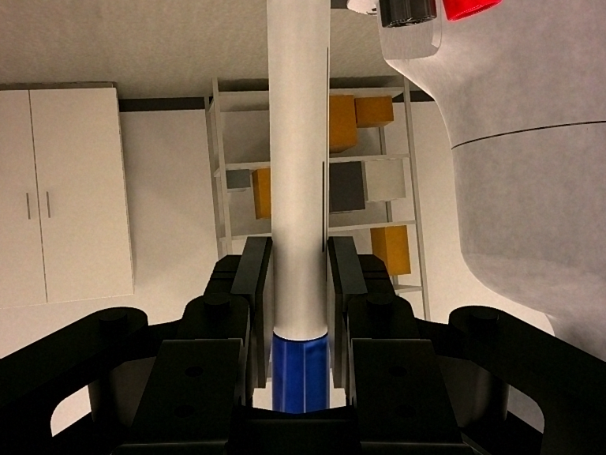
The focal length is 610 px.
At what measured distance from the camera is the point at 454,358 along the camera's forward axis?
4.21 inches

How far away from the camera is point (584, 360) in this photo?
97mm

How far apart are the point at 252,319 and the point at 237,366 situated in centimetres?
3.4

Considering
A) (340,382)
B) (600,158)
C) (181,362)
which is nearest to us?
(181,362)

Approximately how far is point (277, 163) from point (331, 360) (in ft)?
0.15

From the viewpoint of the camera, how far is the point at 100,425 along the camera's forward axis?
0.364 feet

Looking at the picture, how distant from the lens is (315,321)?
0.15 meters

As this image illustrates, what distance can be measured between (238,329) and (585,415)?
0.183ft

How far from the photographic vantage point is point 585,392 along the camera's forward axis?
3.48 inches

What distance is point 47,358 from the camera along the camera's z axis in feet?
0.32

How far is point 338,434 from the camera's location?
0.08 metres

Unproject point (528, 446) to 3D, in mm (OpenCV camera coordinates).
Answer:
(39, 38, 107)

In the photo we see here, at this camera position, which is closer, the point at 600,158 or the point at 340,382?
the point at 340,382

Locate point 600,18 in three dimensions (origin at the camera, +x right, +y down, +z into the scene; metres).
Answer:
(0.158, -0.111, 0.325)

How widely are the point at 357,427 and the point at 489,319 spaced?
40mm

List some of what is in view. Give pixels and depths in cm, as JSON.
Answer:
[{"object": "blue marker", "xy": [309, 54], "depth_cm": 13.7}]

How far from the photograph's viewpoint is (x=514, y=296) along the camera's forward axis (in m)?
0.36

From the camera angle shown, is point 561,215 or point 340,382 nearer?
point 340,382
